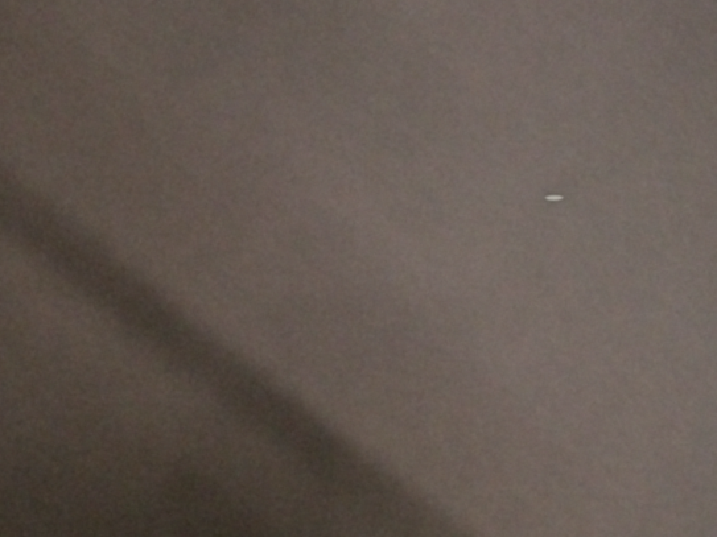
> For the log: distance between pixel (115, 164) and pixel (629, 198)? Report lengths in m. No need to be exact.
0.06
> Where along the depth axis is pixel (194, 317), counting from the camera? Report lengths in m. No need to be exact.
0.19
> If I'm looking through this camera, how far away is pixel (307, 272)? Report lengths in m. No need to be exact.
0.19
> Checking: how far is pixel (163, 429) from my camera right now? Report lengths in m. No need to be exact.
0.19
